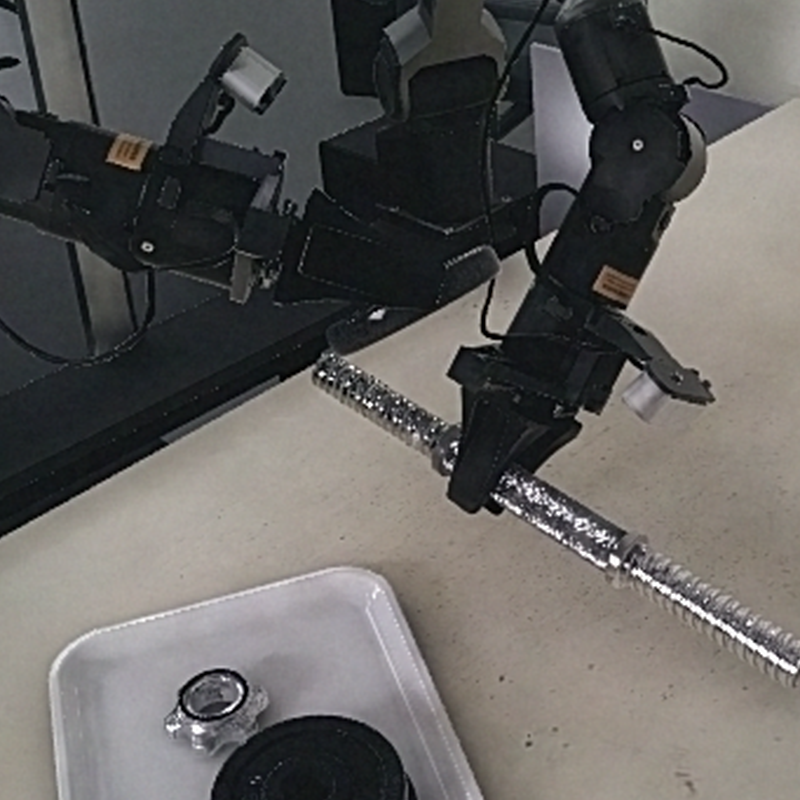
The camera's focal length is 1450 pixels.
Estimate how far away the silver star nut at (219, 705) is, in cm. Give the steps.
Real size ≈ 4.7 cm
Opposite edges: (192, 751), (240, 673)
Apparent size = √((240 - 192)² + (751 - 673)²) = 92 px
Depth = focal length · real size / apparent size = 1450 · 4.7 / 92 = 74.1 cm
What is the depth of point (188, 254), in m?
0.683
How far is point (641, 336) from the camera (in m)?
0.830
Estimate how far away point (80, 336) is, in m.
1.154
